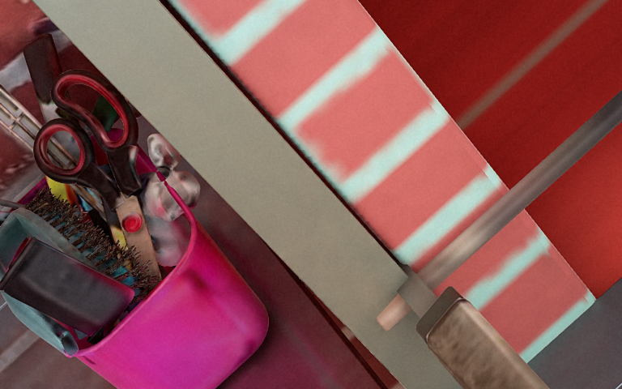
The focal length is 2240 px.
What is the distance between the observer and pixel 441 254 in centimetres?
119.0

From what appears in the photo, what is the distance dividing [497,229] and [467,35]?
31.0 cm

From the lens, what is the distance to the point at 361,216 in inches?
45.94

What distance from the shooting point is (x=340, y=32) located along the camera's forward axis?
1098 mm

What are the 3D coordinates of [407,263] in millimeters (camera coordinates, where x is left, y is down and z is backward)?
(-52, 37, -1196)

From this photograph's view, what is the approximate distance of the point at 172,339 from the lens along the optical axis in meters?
1.49

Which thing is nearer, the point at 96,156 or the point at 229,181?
the point at 229,181

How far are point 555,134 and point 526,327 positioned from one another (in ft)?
0.54

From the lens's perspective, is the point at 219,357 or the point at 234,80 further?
the point at 219,357

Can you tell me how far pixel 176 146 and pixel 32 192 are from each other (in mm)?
530

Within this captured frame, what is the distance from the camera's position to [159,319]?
4.830 feet

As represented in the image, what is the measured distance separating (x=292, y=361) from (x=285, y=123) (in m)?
0.43

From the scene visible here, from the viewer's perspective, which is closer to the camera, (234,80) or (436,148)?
(436,148)

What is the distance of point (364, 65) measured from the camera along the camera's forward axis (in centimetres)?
111.5

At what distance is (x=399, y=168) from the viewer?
3.804ft

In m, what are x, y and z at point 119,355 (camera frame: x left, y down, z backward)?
(0.126, 0.106, -1.472)

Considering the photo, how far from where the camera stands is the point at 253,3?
1067mm
